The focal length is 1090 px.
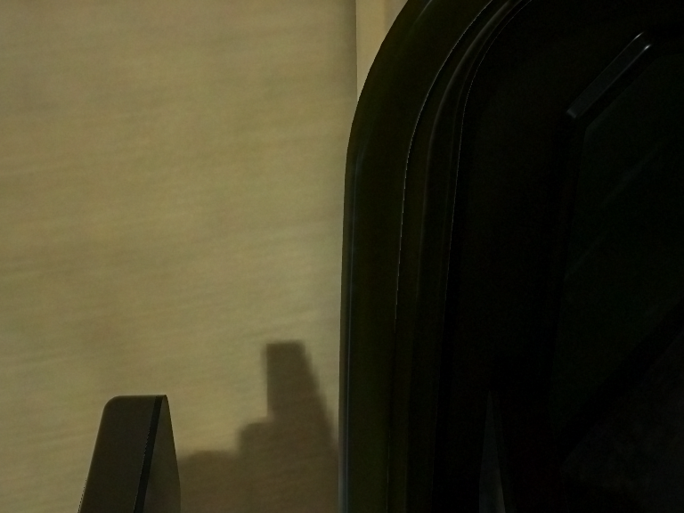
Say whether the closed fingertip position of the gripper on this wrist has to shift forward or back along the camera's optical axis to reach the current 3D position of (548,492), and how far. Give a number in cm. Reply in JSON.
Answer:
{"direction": "back", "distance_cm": 2.2}

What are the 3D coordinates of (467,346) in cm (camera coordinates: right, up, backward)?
(2.1, -1.5, -18.7)

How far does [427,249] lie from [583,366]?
0.076 metres

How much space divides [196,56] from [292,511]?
0.404ft

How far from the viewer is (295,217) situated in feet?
0.697

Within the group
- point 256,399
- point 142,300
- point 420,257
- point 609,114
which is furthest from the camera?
point 256,399

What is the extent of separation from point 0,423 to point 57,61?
83 mm

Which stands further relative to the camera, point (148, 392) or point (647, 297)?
point (148, 392)

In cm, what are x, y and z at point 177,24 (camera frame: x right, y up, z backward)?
(-2.7, 3.9, -18.3)

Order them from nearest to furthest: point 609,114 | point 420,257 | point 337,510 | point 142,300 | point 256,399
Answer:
point 420,257 < point 609,114 < point 142,300 < point 256,399 < point 337,510

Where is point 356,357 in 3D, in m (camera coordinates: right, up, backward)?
(0.002, -0.012, -0.126)

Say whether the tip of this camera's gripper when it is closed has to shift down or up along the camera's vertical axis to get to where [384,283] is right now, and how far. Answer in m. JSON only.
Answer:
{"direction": "up", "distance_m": 0.020}

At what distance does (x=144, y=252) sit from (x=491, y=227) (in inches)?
2.80

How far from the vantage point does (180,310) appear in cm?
22.0

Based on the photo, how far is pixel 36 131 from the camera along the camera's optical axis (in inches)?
7.45

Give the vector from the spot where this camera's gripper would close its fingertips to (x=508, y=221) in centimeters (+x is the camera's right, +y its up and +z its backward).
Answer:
(2.8, 2.9, -3.1)

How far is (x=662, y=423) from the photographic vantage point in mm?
156

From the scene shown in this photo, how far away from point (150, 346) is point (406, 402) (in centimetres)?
9.8

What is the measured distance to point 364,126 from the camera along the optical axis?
0.109 m

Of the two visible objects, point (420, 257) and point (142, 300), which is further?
point (142, 300)

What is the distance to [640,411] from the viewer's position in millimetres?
159

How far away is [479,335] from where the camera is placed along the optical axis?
18.6 cm

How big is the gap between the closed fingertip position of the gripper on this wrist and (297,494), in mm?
123

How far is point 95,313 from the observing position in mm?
215

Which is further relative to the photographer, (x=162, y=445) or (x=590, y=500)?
(x=590, y=500)

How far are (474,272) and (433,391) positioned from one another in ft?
0.112

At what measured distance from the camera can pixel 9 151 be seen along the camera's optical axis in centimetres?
19.0
